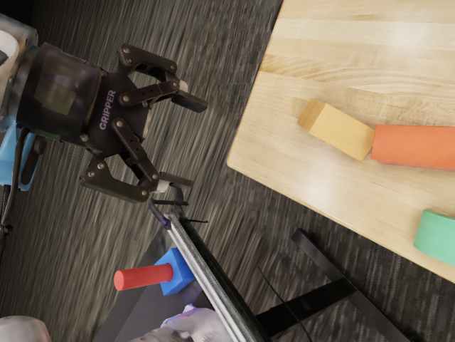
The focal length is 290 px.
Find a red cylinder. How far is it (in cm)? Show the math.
Pixel: (133, 274)
Opposite edges: (114, 281), (173, 271)
Size in pixels = √((173 − 114)² + (281 − 271)²) = 60 px
Physical size ≈ 12.2 cm
Distance = focal length × physical size ÷ size in pixels = 290 × 12.2 ÷ 60 = 59.0 cm
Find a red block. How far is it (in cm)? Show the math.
Pixel: (393, 149)
Opposite edges: (412, 167), (413, 125)
Size in pixels = √((413 − 412)² + (167 − 125)²) = 42 px
Physical size ≈ 4.2 cm
Distance = focal length × physical size ÷ size in pixels = 290 × 4.2 ÷ 42 = 29.0 cm
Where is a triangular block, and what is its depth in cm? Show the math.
Pixel: (322, 128)
Opposite edges: (329, 144), (346, 113)
Size in pixels = √((346 − 329)² + (144 − 113)²) = 35 px
Physical size ≈ 3.8 cm
Distance = focal length × physical size ÷ size in pixels = 290 × 3.8 ÷ 35 = 31.5 cm
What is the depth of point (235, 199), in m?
1.71
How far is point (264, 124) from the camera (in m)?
0.44
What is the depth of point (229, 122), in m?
1.81
